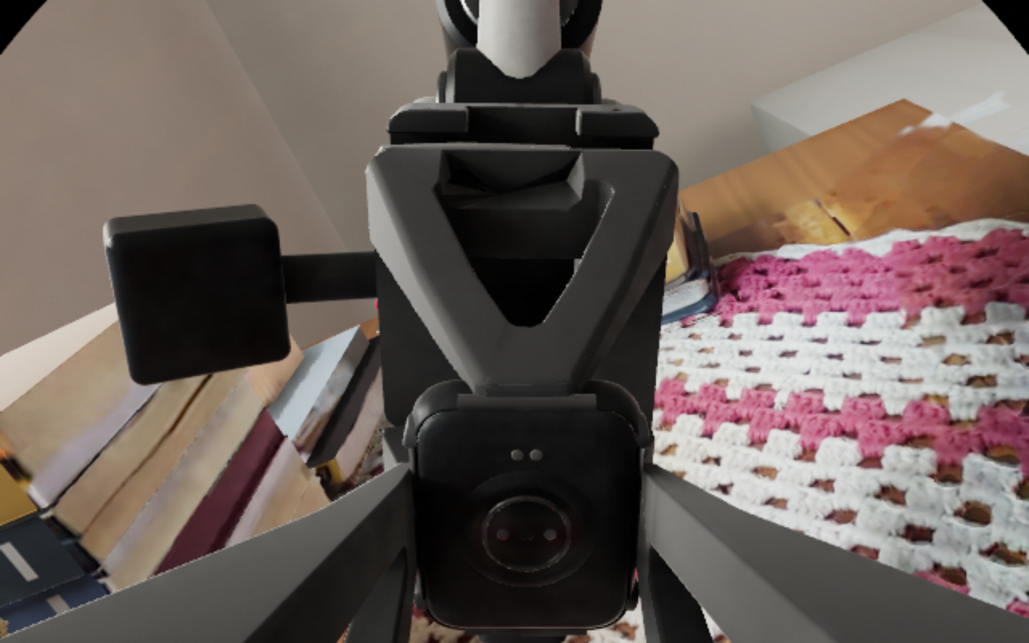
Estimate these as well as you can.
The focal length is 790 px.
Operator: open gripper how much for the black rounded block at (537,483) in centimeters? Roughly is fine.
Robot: 3cm
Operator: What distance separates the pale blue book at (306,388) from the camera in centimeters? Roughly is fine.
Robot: 57cm
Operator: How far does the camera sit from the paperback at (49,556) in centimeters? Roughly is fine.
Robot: 25cm
